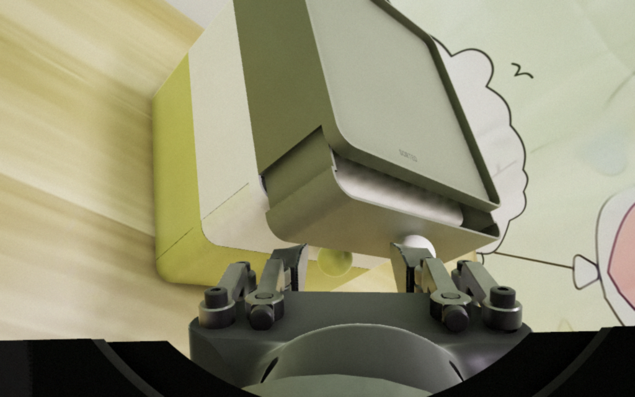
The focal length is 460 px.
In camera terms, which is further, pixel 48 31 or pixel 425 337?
pixel 48 31

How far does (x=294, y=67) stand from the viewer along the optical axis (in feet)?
0.966

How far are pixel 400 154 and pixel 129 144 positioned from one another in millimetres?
247

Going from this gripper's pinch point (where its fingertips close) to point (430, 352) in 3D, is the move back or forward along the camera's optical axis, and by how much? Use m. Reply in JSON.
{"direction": "back", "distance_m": 0.147}

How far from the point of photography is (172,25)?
53.3 cm

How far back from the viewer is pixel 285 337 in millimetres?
119

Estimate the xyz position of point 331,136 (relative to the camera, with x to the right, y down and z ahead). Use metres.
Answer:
(0.008, -0.034, 0.258)

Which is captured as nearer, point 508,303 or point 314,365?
point 314,365

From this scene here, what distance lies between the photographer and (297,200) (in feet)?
0.877

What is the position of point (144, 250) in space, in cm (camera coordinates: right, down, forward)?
(-14.1, 4.2, 37.8)

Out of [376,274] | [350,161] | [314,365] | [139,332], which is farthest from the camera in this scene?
[376,274]

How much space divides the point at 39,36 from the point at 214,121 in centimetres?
18.7

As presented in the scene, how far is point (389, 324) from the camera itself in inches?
4.97

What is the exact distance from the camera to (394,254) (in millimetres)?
218

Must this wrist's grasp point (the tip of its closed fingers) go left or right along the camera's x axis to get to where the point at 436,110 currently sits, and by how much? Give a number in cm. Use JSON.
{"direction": "right", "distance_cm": 8.8}

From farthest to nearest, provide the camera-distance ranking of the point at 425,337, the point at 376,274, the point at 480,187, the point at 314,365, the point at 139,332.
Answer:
1. the point at 376,274
2. the point at 480,187
3. the point at 139,332
4. the point at 425,337
5. the point at 314,365

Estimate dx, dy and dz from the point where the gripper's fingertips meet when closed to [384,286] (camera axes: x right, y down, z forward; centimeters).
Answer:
(6.9, 8.4, 34.4)

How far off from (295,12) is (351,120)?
0.276ft

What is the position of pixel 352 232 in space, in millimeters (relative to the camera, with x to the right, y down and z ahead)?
(22, 22, 296)

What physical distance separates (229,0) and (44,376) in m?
0.405

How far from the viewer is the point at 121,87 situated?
43.9cm

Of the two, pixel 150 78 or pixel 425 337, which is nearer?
pixel 425 337

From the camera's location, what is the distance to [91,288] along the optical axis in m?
0.335

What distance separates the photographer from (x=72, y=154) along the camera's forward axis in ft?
1.224

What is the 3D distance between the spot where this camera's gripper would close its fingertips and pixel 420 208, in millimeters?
127

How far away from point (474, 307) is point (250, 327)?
0.215ft

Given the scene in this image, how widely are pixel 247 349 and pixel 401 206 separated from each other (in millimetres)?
234
